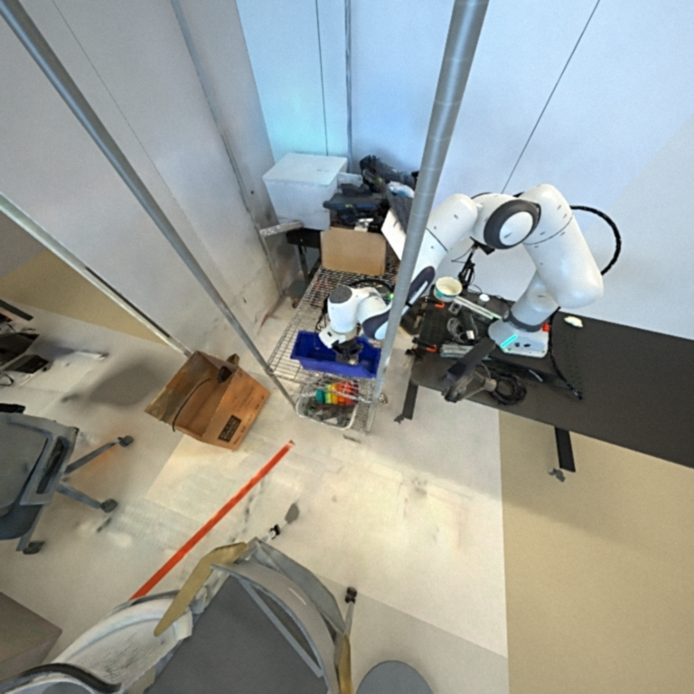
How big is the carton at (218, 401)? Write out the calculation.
Physical size: about 56.5 cm
Endpoints: (176, 373), (252, 424)
Size in pixels = sqrt((252 - 176)^2 + (424 - 373)^2) = 92 px
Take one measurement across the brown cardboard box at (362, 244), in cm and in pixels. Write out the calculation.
Physical size: about 38.0 cm
Endpoints: (321, 238), (387, 249)
Size in pixels = sqrt((387 - 321)^2 + (249 - 238)^2) = 67 px
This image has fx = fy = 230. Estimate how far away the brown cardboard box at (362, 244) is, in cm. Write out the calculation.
Depth = focal length * physical size / size in pixels = 230 * 38.0 / 67 = 130.4 cm
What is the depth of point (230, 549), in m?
0.723
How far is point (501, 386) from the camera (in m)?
0.916
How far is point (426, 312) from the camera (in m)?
1.128
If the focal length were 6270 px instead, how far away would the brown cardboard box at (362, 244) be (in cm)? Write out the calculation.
Depth = focal length * physical size / size in pixels = 6270 * 38.0 / 67 = 3556.1 cm
